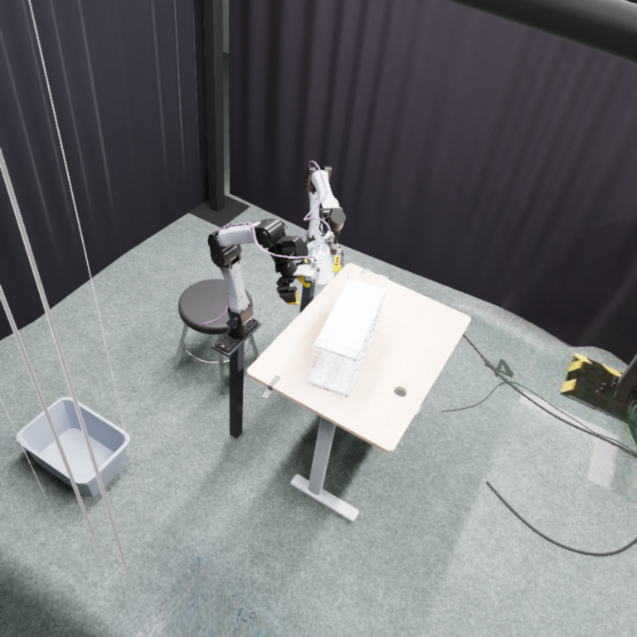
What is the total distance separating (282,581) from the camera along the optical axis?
2.237 m

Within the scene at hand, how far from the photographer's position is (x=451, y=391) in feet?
9.899

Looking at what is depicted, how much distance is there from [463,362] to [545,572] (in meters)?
1.141

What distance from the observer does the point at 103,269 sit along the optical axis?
339.9 centimetres

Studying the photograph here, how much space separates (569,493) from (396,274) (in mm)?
1607

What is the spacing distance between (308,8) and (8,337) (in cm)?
229.1

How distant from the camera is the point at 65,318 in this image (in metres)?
3.097

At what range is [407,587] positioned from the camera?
2272mm

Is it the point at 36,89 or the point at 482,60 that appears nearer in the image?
the point at 36,89

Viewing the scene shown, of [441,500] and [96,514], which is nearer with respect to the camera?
[96,514]

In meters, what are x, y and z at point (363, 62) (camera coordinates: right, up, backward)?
(0.234, 1.325, -3.008)

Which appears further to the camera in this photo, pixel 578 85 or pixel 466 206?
pixel 466 206

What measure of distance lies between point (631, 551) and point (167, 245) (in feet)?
9.628

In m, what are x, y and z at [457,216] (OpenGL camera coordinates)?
(0.788, 0.577, -3.296)

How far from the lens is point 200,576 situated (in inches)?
87.33

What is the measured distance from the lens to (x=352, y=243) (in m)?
3.771

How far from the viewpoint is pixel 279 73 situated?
10.831 ft
